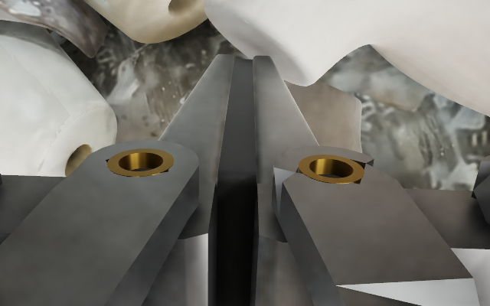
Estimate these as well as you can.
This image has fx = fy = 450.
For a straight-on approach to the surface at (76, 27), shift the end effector 66 mm to the left and 7 mm up.
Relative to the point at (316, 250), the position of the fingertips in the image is higher.
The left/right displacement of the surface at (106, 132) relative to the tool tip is 56 mm to the left.
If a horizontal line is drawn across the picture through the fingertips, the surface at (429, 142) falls below it.
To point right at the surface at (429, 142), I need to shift 78 mm to the right and 40 mm down.
